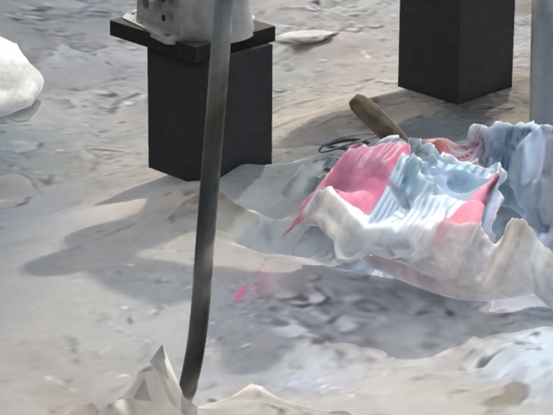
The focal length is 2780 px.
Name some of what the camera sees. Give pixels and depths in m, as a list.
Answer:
- crumpled cement bag [430, 224]: 3.789 m
- trowel [361, 104]: 4.008 m

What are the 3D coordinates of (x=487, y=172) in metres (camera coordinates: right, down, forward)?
(0.297, -0.049, 3.913)

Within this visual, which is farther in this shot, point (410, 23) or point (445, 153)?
point (410, 23)

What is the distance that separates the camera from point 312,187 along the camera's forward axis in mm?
4199

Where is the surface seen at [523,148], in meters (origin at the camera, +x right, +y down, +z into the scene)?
(0.358, -0.085, 4.039)

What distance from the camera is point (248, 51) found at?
171.43 inches

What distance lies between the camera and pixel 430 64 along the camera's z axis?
476.9cm

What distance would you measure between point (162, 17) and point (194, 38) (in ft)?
0.22

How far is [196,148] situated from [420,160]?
0.57 m

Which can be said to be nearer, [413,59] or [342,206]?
[342,206]

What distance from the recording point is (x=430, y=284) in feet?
12.63

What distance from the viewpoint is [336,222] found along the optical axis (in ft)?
12.69

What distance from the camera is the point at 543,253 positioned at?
3816 millimetres

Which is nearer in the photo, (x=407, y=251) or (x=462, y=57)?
(x=407, y=251)

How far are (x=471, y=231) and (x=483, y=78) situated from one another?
1018 mm

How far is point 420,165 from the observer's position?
388.7 cm

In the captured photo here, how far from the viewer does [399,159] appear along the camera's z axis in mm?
3902

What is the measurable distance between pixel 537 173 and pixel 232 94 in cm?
56.9
